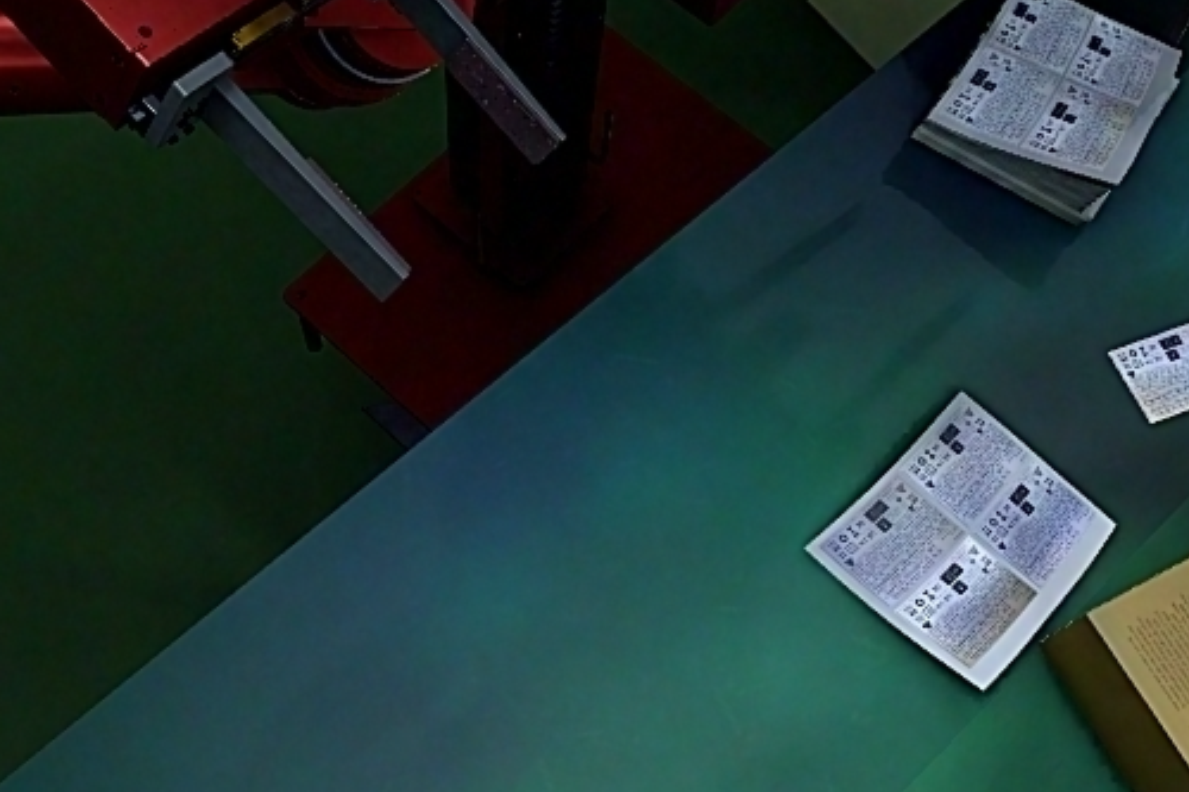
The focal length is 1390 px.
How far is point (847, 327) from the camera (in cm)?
106.8
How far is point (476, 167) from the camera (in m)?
1.602
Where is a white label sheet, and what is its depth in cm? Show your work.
Pixel: (892, 550)
Endpoints: (853, 578), (930, 501)
Size in pixels = √((930 - 853)² + (578 - 501)²) = 109 px
Physical size ≈ 8.1 cm
Depth = focal length · physical size / size in pixels = 1390 · 8.1 / 109 = 103.3 cm
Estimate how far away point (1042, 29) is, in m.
1.138
